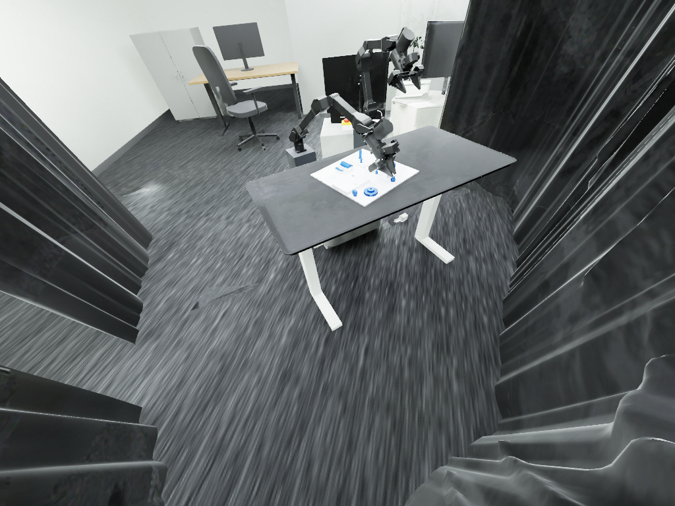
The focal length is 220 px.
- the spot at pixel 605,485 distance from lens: 0.3m
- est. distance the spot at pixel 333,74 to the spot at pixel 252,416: 2.5m
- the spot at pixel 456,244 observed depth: 1.8m
